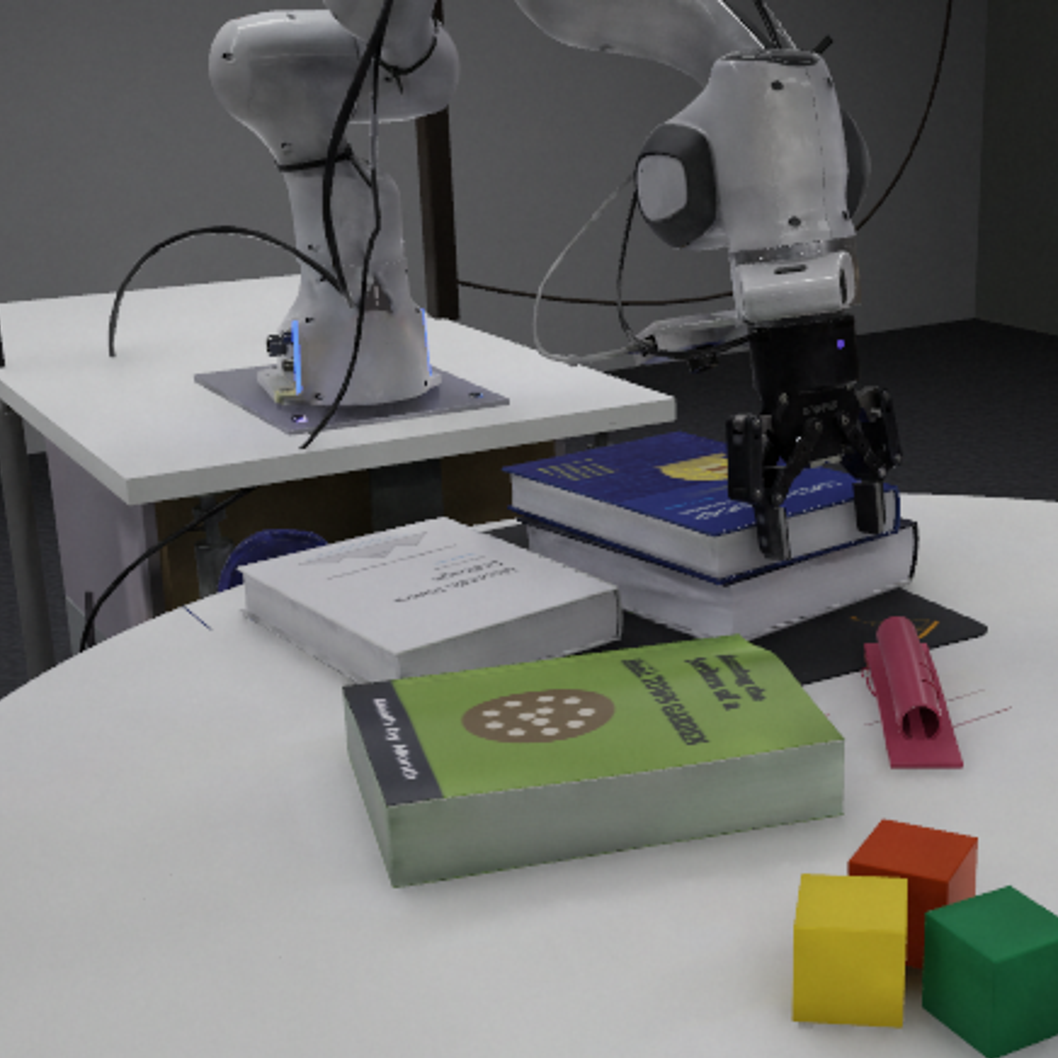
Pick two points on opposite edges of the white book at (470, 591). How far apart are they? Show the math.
Physical span ≈ 25.9 cm
Edge pixels: (250, 620), (591, 576)
Apparent span = sqrt((591 - 250)^2 + (620 - 576)^2) = 344 px
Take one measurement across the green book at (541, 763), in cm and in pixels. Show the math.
Physical span ≈ 26.5 cm
Edge pixels: (359, 788), (834, 725)
Apparent span = sqrt((834 - 359)^2 + (788 - 725)^2) = 479 px
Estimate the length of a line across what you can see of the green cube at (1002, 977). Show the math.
Physical span ≈ 7.7 cm
Edge pixels: (1002, 888), (1002, 1057)
Apparent span = 1057 - 888 = 169 px
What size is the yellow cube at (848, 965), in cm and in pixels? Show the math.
Physical span ≈ 6.7 cm
Edge pixels: (846, 1023), (852, 876)
Apparent span = sqrt((852 - 846)^2 + (1023 - 876)^2) = 147 px
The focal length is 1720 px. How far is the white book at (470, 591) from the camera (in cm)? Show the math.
Depth = focal length * physical span / apparent span = 1720 * 25.9 / 344 = 129.5 cm
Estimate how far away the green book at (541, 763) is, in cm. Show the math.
Depth = focal length * physical span / apparent span = 1720 * 26.5 / 479 = 95.2 cm
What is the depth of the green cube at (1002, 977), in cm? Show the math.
Depth = focal length * physical span / apparent span = 1720 * 7.7 / 169 = 78.4 cm
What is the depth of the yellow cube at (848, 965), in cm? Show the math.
Depth = focal length * physical span / apparent span = 1720 * 6.7 / 147 = 78.4 cm
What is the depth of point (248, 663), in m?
1.210
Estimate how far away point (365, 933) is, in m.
0.860
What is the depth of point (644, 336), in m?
1.218
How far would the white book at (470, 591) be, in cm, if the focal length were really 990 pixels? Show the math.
Depth = focal length * physical span / apparent span = 990 * 25.9 / 344 = 74.5 cm
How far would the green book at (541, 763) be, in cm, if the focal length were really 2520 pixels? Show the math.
Depth = focal length * physical span / apparent span = 2520 * 26.5 / 479 = 139.4 cm
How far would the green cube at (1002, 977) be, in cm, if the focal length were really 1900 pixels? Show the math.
Depth = focal length * physical span / apparent span = 1900 * 7.7 / 169 = 86.6 cm
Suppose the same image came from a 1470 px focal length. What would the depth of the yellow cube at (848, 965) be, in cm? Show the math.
Depth = focal length * physical span / apparent span = 1470 * 6.7 / 147 = 67.0 cm
